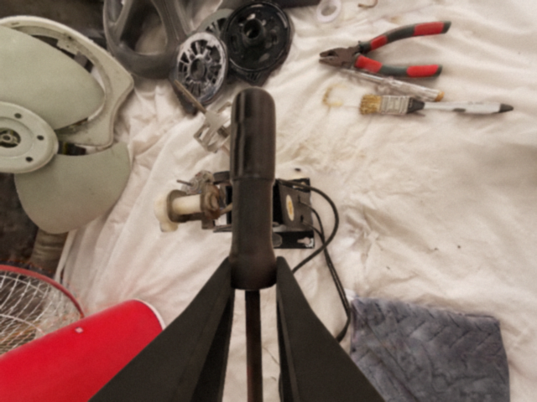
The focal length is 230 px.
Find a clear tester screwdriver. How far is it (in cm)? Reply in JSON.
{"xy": [408, 86], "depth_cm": 30.4}
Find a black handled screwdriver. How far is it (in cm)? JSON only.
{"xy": [259, 126], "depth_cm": 9.1}
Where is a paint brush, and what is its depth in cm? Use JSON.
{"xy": [383, 106], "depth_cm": 31.6}
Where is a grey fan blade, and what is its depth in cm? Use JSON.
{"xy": [26, 59], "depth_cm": 38.5}
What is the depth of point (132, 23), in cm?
48.8
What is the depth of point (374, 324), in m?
0.281
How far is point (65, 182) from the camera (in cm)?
43.0
